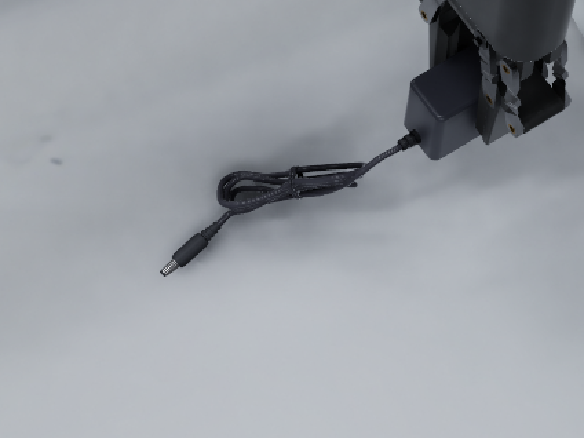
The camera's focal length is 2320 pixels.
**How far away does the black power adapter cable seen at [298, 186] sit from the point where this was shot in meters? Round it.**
about 1.2 meters

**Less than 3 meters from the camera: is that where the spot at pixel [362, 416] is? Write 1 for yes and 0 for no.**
1

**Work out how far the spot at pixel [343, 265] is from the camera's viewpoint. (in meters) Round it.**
about 1.3 meters

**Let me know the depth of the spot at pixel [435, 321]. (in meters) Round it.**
about 1.3 meters

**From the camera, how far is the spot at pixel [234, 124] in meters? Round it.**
about 1.3 meters

